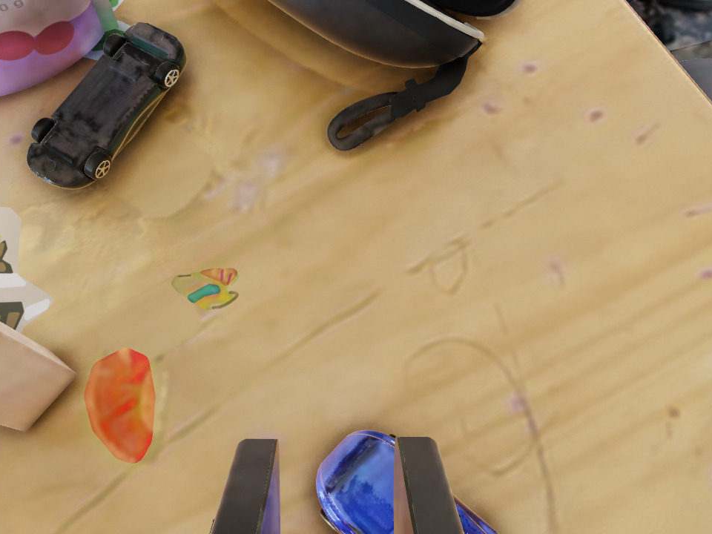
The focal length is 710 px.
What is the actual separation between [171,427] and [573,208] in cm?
16.5

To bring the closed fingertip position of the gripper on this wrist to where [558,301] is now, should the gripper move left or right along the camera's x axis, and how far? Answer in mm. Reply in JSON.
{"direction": "right", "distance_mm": 75}

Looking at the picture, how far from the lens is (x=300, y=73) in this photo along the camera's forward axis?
285mm

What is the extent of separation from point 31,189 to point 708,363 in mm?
253

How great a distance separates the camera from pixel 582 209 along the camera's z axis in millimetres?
268

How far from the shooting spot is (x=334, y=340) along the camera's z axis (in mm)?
248

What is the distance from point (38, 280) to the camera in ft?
0.828

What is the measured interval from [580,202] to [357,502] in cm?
13.9

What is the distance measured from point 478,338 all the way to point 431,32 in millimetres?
108

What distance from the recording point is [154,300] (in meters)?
0.251

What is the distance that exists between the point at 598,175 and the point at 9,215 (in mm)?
222

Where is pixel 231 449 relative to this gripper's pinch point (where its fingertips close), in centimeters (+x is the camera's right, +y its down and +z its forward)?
(-3.9, 2.2, 11.4)

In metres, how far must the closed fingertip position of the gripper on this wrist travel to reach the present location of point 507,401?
0.134

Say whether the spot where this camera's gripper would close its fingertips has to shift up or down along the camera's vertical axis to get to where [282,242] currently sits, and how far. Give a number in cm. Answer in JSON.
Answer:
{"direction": "up", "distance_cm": 4.7}

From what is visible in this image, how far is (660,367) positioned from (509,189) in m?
0.083

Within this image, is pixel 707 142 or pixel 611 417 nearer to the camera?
pixel 611 417

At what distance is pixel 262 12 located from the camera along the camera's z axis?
0.294 metres

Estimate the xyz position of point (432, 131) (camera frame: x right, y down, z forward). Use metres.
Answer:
(0.030, -0.053, 0.277)

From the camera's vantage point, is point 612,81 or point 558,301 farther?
point 612,81

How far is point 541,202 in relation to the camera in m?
0.269

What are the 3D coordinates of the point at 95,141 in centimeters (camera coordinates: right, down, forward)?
(-9.3, -4.5, 25.1)

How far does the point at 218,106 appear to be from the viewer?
0.278 metres

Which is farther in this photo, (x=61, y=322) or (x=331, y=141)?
(x=331, y=141)

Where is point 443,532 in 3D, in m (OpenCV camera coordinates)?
(0.011, 0.033, 0.090)

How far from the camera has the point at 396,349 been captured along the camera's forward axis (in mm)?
248
